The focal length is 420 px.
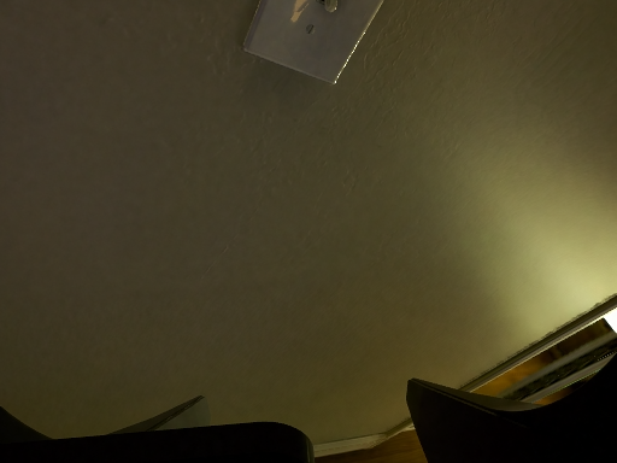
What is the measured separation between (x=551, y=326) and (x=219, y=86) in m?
1.019

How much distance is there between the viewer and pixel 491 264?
0.672 m

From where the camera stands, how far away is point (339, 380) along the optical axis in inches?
36.26

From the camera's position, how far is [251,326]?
622mm

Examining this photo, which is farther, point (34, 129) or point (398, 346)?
point (398, 346)

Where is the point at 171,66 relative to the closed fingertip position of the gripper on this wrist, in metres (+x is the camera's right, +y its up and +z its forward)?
(-0.096, 0.176, 0.139)

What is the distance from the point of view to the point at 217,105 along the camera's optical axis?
32.5 cm

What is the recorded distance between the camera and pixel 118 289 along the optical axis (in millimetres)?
474

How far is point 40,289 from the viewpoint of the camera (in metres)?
0.441

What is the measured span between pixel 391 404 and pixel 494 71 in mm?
1057

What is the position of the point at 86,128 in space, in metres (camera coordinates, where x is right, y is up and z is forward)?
(-0.166, 0.077, 0.313)

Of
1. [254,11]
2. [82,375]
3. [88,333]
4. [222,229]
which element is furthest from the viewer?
[82,375]

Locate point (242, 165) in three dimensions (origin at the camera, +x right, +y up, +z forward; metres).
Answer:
(-0.059, 0.059, 0.378)

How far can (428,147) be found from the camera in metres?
0.423

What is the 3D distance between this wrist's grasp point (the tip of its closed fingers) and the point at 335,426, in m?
1.203

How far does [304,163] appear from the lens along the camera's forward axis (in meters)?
0.395

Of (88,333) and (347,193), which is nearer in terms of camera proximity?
(347,193)

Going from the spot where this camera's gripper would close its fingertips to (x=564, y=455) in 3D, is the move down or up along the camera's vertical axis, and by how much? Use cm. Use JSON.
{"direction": "up", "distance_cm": 2.4}

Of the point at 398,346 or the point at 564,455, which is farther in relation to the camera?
the point at 398,346

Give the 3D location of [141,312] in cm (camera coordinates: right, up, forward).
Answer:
(-20.7, -10.1, 52.1)

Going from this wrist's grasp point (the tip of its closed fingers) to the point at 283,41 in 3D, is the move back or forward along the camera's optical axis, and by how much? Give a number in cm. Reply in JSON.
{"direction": "forward", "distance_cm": 14.1}

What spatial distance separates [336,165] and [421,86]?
0.340 feet

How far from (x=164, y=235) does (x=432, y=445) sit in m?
0.350

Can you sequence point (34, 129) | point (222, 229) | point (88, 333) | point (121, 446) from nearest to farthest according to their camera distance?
point (121, 446), point (34, 129), point (222, 229), point (88, 333)

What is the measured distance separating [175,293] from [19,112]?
270 millimetres

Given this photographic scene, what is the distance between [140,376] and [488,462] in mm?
662

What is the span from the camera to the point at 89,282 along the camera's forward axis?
1.481ft
